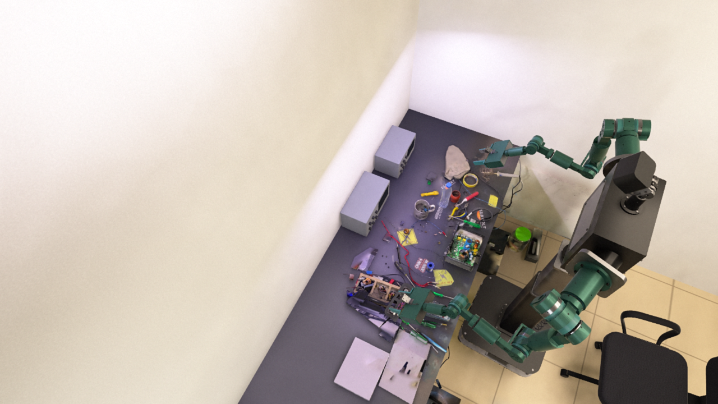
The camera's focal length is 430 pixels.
Tip to tip, the oscilloscope @ [376, 188] measures about 0.34 m.
End to end, the bench power supply @ [397, 155] spans about 0.30 m.
The estimated depth of the oscilloscope @ [376, 188] from the camera is 2.43 m.
The real width of the bench power supply @ [397, 155] is roughly 0.19 m.
The bench power supply @ [397, 155] has a depth from the camera of 2.56 m.
